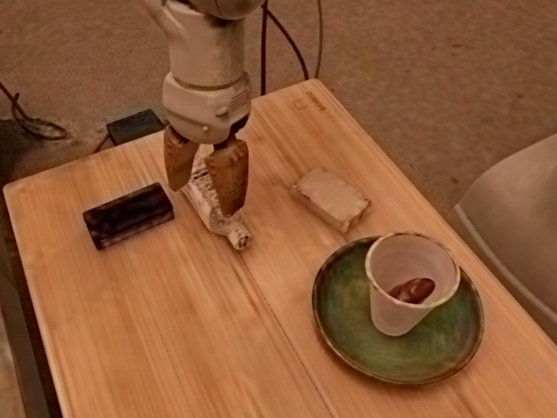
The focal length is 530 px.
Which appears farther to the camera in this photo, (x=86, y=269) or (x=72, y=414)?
(x=86, y=269)

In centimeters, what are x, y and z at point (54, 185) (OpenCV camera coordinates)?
(-37.3, -3.9, 85.4)

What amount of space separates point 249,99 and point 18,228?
45.6 centimetres

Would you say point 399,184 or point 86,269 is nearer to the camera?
point 86,269

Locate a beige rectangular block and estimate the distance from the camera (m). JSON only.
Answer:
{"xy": [349, 206], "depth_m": 0.798}

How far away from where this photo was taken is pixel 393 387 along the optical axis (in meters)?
0.654

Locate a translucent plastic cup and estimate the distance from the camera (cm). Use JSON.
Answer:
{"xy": [391, 259], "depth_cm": 66.0}

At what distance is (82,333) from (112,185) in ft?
0.869

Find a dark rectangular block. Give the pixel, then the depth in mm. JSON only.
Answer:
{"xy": [159, 211], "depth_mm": 784}

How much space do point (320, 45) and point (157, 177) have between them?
3.648 ft

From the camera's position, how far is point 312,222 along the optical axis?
31.88 inches

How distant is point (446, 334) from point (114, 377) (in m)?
0.426

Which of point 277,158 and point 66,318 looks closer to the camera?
point 66,318

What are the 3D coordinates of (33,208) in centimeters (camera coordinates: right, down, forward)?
(-39.6, -0.1, 82.4)

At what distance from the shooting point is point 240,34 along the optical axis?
1.756ft

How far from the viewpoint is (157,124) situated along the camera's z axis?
4.989 ft

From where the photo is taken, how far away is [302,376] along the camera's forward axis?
0.660 meters

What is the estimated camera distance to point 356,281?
732 millimetres

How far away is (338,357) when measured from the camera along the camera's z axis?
676mm

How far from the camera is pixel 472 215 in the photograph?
1170 mm
